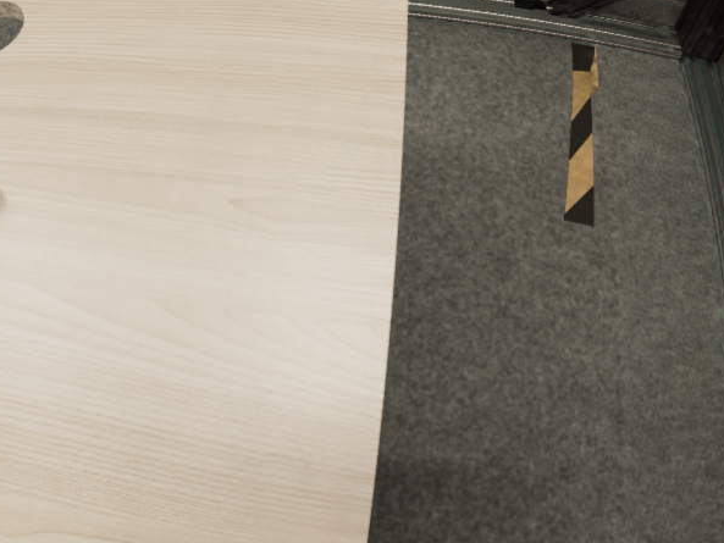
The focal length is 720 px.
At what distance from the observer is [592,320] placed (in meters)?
1.015

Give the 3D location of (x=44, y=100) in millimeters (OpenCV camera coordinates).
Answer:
(-166, -92, 349)

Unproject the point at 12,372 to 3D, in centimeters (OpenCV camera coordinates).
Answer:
(-15.0, 4.4, 28.4)

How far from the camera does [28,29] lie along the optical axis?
37.1 centimetres

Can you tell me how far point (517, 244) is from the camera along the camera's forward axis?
105.8cm

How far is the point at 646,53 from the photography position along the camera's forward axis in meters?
1.257

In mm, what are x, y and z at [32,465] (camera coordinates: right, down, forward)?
(-134, 81, 267)

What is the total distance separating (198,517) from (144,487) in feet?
0.083

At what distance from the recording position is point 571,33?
124.5cm

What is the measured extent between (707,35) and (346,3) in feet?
3.535

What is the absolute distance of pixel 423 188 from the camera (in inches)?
42.78

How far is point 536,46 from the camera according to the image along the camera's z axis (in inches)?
48.94

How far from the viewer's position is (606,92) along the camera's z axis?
121.1 cm

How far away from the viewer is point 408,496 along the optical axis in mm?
885
